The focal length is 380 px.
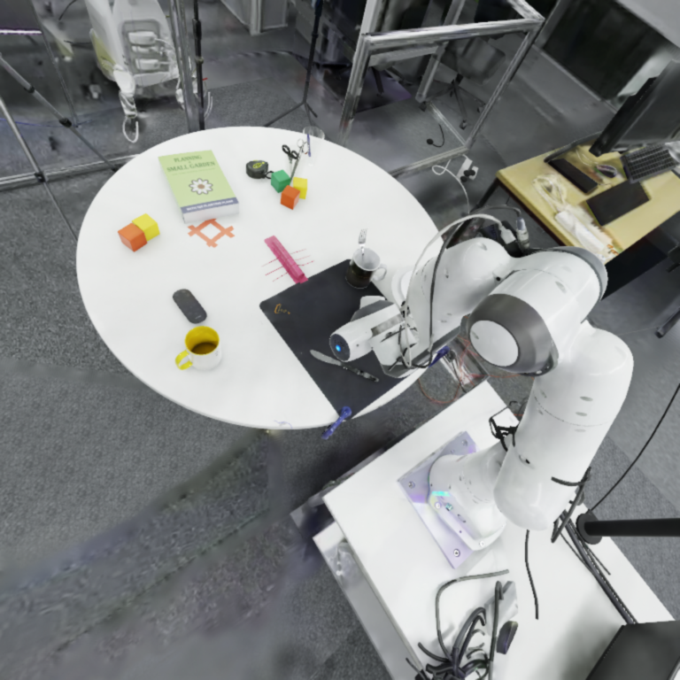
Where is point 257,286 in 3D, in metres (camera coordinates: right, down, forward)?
(-0.251, -0.163, 1.145)

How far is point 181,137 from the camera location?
1.352 meters

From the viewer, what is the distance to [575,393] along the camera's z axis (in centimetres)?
48.3

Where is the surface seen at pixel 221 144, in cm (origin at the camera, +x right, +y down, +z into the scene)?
(-43.3, -71.6, 138.3)

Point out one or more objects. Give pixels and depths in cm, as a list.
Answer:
- dark pink roll (287, 265): 120.2 cm
- green book (193, 195): 119.0 cm
- black remote control (184, 303): 105.5 cm

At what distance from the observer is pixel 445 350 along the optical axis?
1162mm

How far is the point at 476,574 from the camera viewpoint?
2.953 ft

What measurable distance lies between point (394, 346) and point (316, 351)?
323 millimetres

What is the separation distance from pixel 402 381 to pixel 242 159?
38.62 inches

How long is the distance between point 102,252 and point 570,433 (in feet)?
3.949

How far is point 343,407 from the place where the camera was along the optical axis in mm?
1027

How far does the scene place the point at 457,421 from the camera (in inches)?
42.01

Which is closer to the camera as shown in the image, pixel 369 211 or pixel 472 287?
pixel 472 287

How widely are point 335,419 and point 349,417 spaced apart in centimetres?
3.9

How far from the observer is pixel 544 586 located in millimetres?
923

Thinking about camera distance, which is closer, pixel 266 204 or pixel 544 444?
pixel 544 444

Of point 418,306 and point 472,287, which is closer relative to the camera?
point 472,287

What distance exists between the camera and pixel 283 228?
127.1cm
